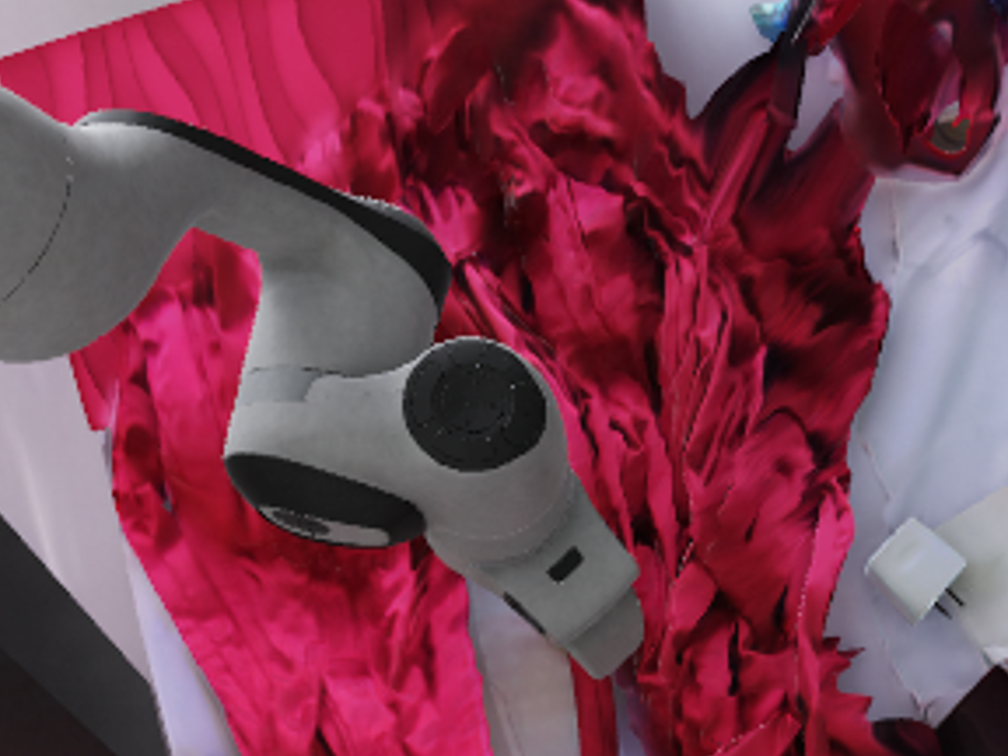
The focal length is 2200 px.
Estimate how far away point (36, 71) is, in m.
1.616
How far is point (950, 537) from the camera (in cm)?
149.8
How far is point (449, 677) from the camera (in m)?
1.452
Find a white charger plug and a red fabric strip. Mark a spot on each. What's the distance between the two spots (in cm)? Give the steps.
White charger plug: at (901, 579), depth ≈ 146.3 cm
Red fabric strip: at (600, 754), depth ≈ 144.7 cm
Gap in the image plane ≈ 23.1 cm
Depth gap = 146.3 − 144.7 = 1.6 cm
Distance = √(gap in the image plane² + depth gap²) = √(23.1² + 1.6²) = 23.2 cm
